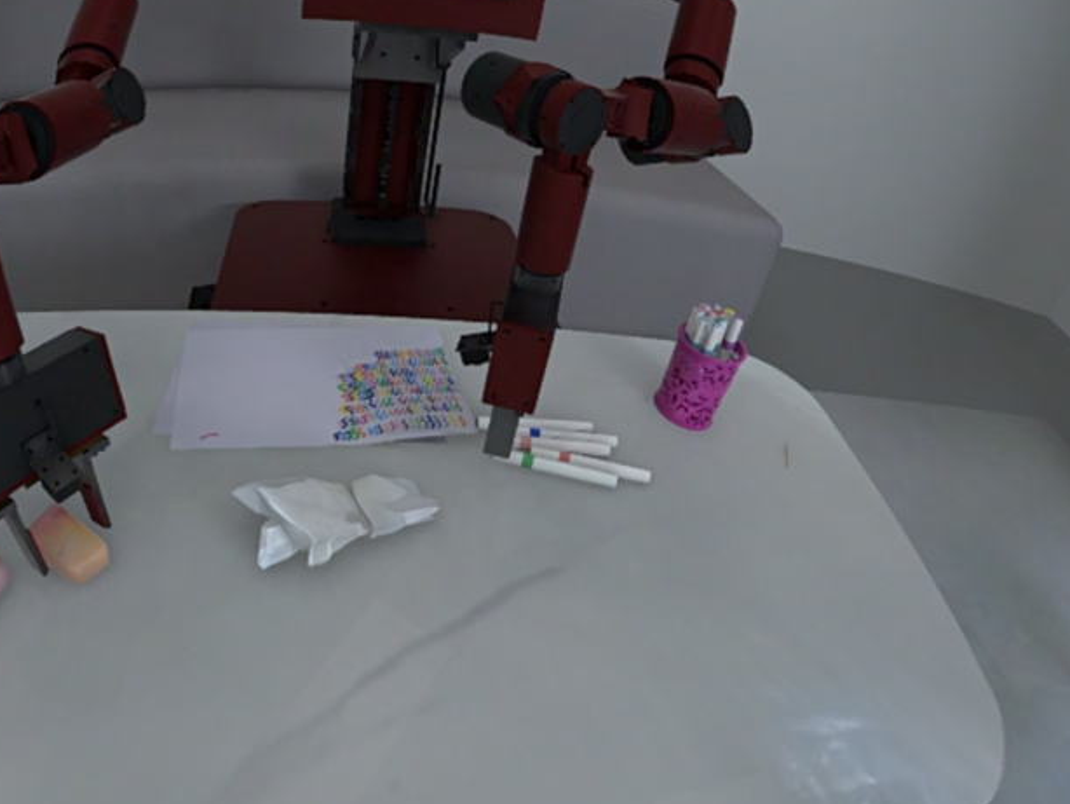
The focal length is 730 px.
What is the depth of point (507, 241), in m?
1.315
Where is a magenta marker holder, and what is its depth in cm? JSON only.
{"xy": [692, 377], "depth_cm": 76.0}
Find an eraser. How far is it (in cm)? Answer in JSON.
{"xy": [67, 545], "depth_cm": 53.2}
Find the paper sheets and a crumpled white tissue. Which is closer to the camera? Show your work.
Paper sheets: pixel (387, 389), depth ≈ 76.2 cm
Crumpled white tissue: pixel (323, 508), depth ≈ 56.0 cm
Comparison: 56.0 < 76.2
Closer: crumpled white tissue
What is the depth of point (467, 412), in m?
0.739
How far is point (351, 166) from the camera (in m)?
1.150
